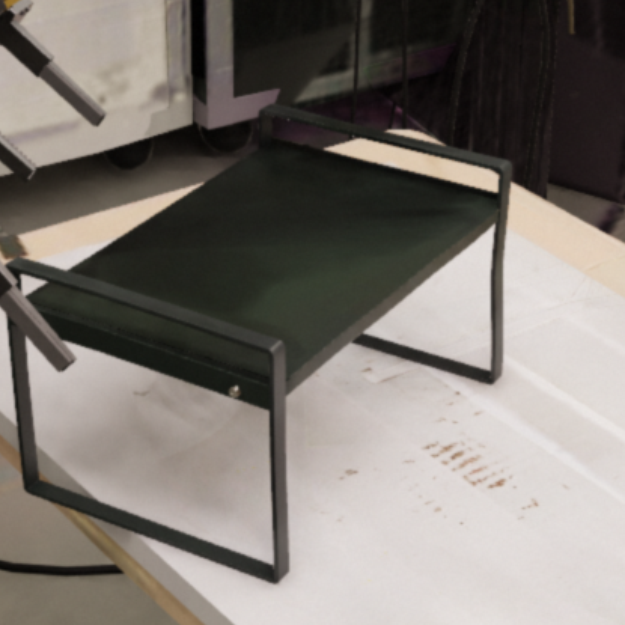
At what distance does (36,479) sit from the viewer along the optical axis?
1514 millimetres

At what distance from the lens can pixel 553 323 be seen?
1.730 m

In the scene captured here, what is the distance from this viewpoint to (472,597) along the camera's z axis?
4.611 ft

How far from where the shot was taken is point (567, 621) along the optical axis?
4.539ft

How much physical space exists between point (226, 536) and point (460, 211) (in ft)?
0.984

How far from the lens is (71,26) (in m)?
3.283

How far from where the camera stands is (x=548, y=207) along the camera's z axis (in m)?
1.961

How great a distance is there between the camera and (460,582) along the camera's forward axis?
1.420 meters

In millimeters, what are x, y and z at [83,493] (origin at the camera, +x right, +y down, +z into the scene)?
(-161, 127, 1518)

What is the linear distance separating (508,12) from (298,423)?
126.4cm

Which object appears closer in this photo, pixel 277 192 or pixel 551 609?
pixel 551 609

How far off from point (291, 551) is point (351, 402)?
7.83 inches

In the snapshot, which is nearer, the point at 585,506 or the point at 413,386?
the point at 585,506

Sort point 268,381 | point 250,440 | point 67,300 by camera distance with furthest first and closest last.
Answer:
point 250,440
point 67,300
point 268,381

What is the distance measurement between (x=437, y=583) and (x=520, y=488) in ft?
0.427

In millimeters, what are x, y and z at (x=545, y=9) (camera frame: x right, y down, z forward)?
(293, -380, 2682)

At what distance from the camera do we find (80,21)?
329.0 cm
